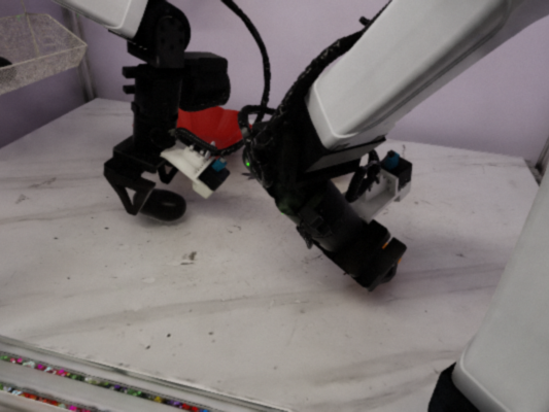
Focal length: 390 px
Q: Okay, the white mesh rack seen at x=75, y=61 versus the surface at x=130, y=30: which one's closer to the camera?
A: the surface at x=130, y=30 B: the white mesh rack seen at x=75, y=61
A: A
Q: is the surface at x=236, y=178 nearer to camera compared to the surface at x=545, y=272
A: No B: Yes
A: A
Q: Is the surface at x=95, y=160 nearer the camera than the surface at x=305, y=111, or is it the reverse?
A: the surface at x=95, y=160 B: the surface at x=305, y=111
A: B
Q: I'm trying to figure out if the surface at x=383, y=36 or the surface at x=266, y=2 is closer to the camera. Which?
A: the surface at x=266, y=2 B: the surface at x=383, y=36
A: B
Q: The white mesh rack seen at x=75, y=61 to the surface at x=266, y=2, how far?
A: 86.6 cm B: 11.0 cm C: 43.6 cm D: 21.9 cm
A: C
